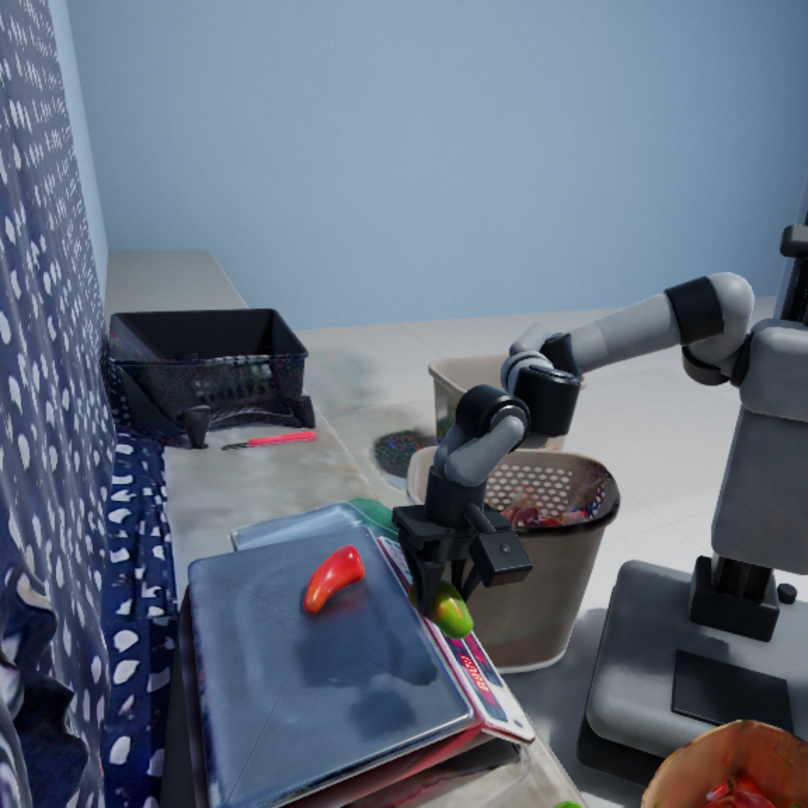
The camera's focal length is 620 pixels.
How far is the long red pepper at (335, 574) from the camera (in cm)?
68.3
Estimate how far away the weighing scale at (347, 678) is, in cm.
59.2
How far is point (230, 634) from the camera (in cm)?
65.2
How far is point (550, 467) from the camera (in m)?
1.436
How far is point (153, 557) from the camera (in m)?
0.910
